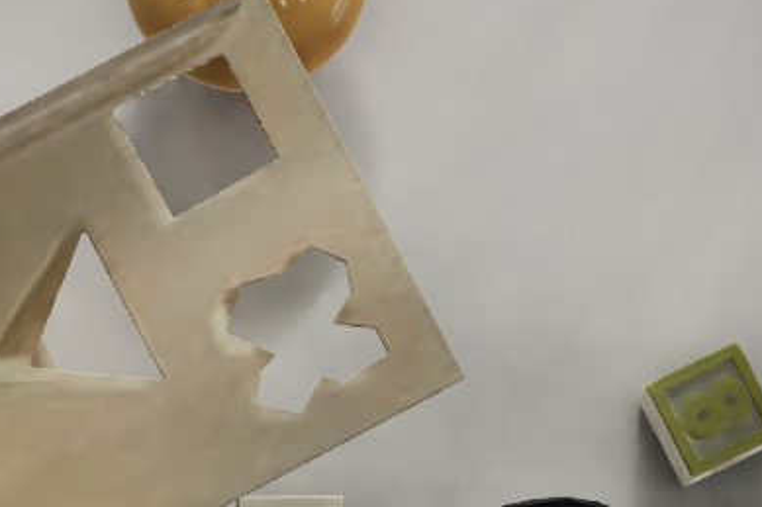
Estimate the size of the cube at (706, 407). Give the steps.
Physical size ≈ 3.1 cm
Edge pixels: (685, 364), (734, 461)
Size in pixels = sqrt((734 - 685)^2 + (461 - 364)^2) = 109 px
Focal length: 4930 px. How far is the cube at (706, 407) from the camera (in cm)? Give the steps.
Depth = focal length * physical size / size in pixels = 4930 * 3.1 / 109 = 140.2 cm
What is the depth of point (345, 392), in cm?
130.6
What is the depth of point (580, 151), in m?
1.448
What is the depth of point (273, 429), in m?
1.304
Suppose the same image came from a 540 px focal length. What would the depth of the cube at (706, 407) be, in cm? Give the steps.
Depth = focal length * physical size / size in pixels = 540 * 3.1 / 109 = 15.4 cm
